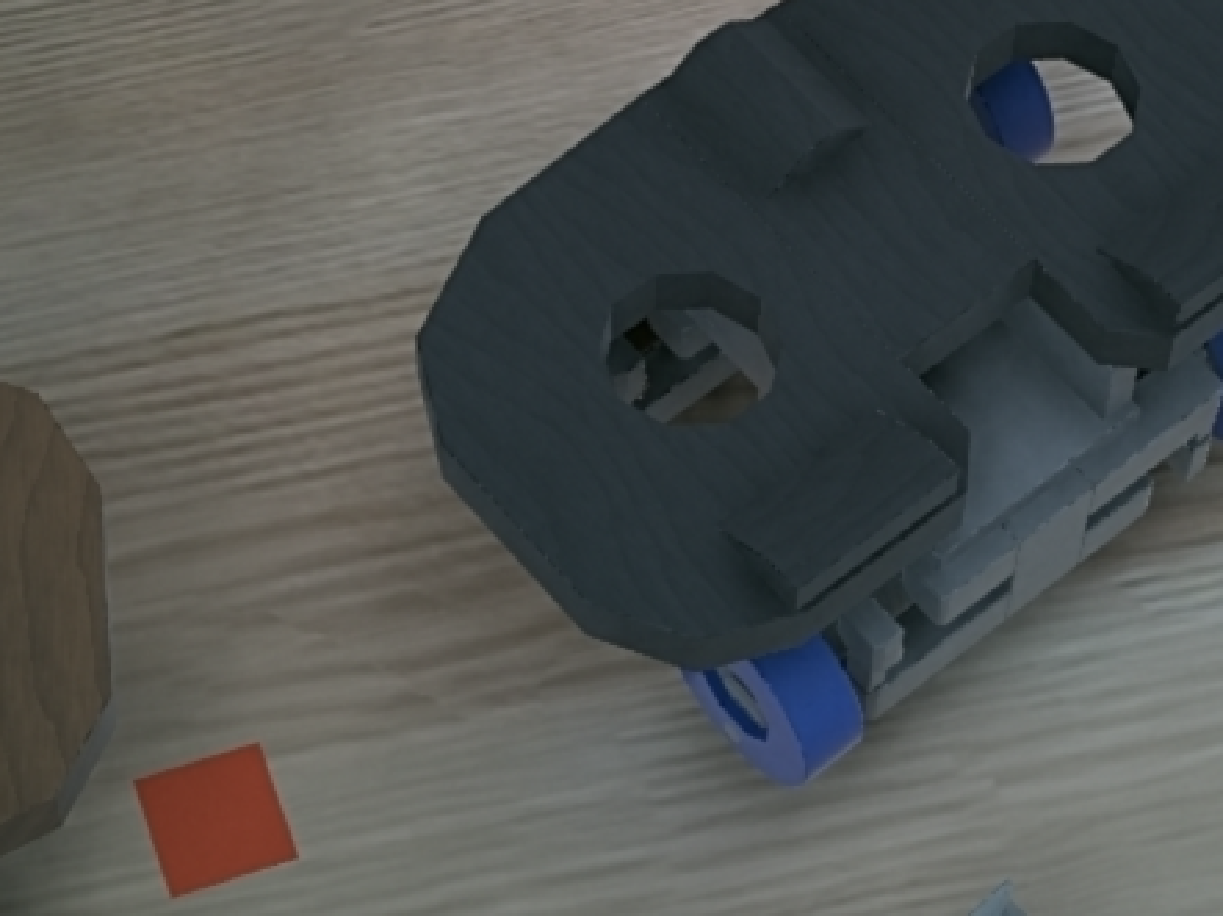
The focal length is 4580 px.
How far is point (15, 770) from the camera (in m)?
0.607
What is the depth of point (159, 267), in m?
0.729
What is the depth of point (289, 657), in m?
0.690
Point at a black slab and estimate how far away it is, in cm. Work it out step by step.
Position in the image: (872, 333)
Edge pixels: (700, 38), (1107, 539)
Span in pixels = √((1107 − 700)² + (539 − 38)²) = 645 px
Physical span ≈ 9.7 cm
Depth = focal length × physical span / span in pixels = 4580 × 9.7 / 645 = 68.9 cm
